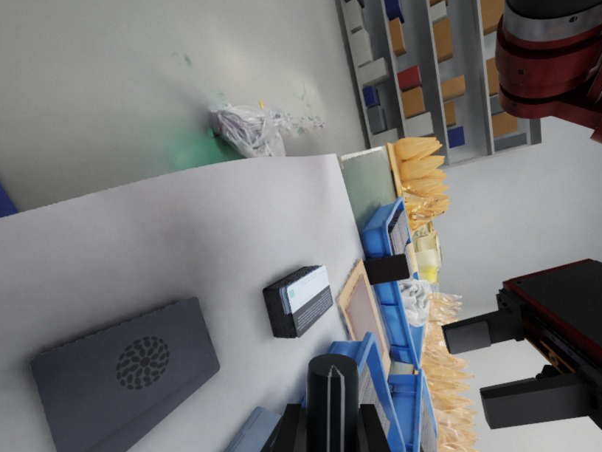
As far as I can tell, the pointed orange-tan ornaments @ [418, 170] are 36.0 in from the camera.
Given the spot at [488, 337] and the spot at [58, 168], the farther one from the lens is the spot at [58, 168].
The z-distance from the camera to the blue bin @ [413, 337] is 25.5 in.
